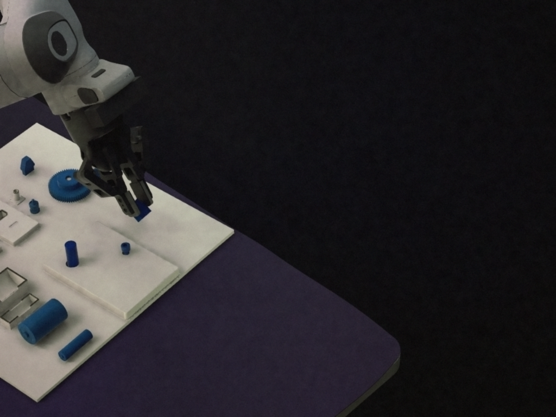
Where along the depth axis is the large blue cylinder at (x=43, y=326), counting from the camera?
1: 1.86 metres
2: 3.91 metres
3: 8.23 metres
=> 1
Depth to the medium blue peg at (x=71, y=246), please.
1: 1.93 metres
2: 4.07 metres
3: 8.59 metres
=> 1
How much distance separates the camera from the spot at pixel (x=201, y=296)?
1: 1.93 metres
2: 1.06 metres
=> 1
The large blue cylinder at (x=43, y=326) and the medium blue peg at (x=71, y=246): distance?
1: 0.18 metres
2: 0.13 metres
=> 2
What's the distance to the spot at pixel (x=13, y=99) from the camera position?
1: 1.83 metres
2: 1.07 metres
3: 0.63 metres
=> 1
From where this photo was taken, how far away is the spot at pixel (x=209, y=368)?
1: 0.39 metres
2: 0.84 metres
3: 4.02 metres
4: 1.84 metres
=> 4
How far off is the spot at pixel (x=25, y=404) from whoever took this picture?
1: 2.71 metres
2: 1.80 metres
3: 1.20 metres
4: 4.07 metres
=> 2
